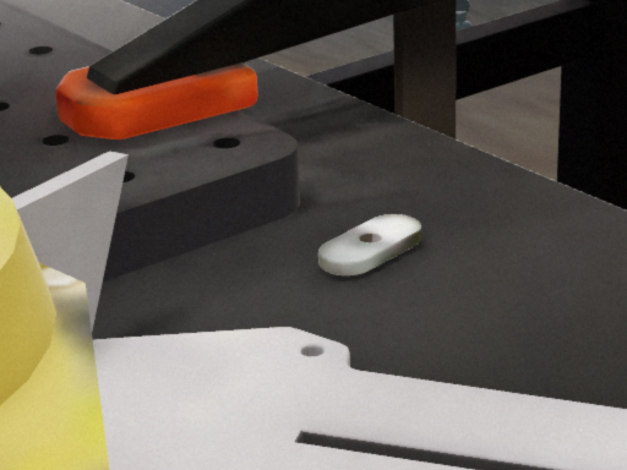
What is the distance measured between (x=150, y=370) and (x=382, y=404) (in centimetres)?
4.1

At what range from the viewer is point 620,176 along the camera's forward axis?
1.370 meters

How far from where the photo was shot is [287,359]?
29.5 cm

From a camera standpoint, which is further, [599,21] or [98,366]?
[599,21]

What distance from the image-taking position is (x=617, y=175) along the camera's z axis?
4.487ft

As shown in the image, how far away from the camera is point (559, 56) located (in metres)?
1.295

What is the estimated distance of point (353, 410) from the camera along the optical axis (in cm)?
28.0

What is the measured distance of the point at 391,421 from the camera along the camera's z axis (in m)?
0.276

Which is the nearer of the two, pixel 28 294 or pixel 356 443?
pixel 28 294

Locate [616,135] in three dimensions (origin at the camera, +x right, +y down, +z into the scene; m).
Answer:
(0.230, -0.076, 1.351)

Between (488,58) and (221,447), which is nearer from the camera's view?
(221,447)

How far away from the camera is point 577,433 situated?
271 millimetres

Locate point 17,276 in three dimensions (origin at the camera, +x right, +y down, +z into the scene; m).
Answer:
(-0.033, 0.005, 0.199)

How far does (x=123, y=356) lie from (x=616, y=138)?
1090 millimetres

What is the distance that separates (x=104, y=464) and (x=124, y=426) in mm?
98

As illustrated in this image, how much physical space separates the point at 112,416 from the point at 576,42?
41.67 inches

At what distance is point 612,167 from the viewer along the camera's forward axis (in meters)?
1.361

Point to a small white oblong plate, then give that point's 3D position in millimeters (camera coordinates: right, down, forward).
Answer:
(353, 256), at (7, 4, 333)
